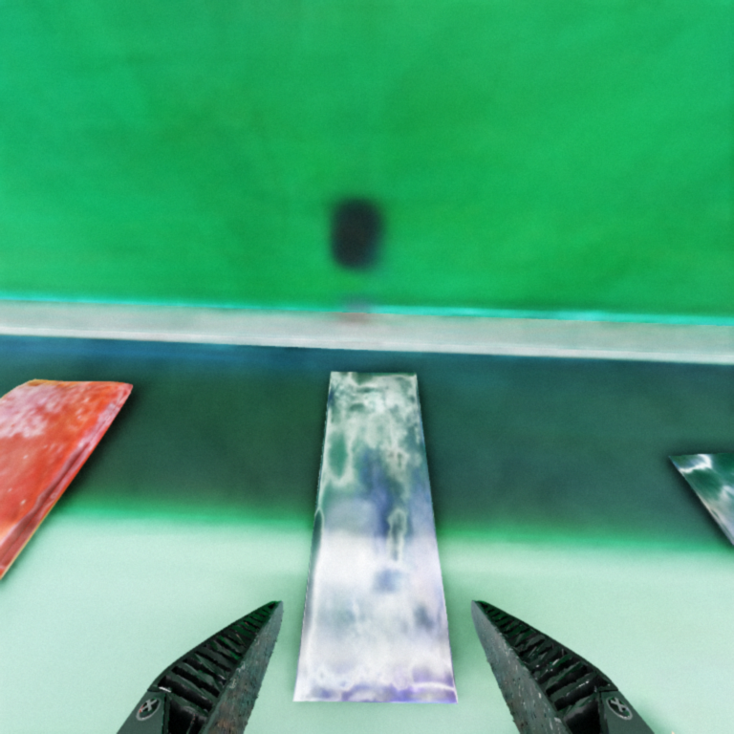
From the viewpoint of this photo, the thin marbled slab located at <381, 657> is thirteen centimetres away.
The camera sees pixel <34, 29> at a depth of fourteen centimetres.
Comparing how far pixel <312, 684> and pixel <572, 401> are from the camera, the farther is pixel <572, 401>.
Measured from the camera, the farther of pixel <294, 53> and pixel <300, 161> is pixel <300, 161>.
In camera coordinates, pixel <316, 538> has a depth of sixteen centimetres.
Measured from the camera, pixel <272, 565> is sixteen centimetres away.
